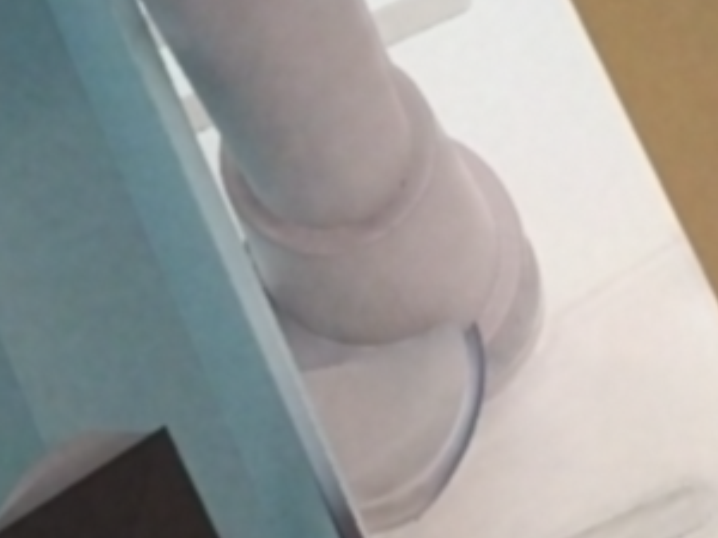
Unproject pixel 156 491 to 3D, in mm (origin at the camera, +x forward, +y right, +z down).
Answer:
(488, -27, 29)

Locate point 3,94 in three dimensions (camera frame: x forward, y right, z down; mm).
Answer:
(622, -60, -29)

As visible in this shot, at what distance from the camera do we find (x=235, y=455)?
1.964 ft

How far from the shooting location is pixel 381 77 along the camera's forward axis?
21.30 inches

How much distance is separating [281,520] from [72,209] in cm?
7.7

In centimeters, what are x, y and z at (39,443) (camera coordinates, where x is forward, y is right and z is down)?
(60.1, -5.2, 2.8)

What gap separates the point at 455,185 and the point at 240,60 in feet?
0.347

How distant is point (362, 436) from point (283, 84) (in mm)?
122

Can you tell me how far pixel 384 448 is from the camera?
0.614 m

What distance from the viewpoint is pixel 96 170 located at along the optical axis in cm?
61.6

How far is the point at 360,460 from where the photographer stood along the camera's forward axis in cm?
61.3

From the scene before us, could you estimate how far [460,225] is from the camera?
1.969ft

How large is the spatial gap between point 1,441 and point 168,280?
0.152 ft

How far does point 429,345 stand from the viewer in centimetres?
61.8

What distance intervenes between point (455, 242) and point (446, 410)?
0.106 feet

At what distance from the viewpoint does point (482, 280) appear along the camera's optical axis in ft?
2.052

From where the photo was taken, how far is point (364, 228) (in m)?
0.572

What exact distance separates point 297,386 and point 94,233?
0.139 metres
